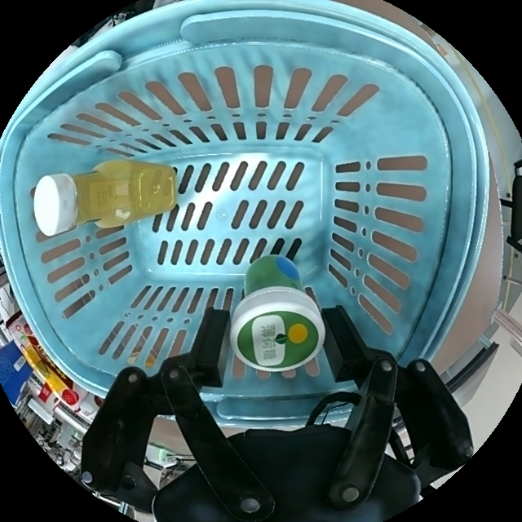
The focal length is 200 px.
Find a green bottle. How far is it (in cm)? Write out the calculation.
Position in the image: (275, 292)
Opposite edges: (239, 303), (324, 329)
Span in the image = sqrt((324 - 239)^2 + (329 - 303)^2) = 89 px
True span: about 4.9 cm
Distance = focal length * true span / span in the image = 200 * 4.9 / 89 = 11.0 cm
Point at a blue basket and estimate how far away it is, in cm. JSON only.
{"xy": [280, 37], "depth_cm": 4.2}
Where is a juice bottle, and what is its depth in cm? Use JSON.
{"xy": [154, 185], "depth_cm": 16.5}
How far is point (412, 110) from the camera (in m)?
0.06
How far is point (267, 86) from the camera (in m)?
0.18
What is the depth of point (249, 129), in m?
0.15
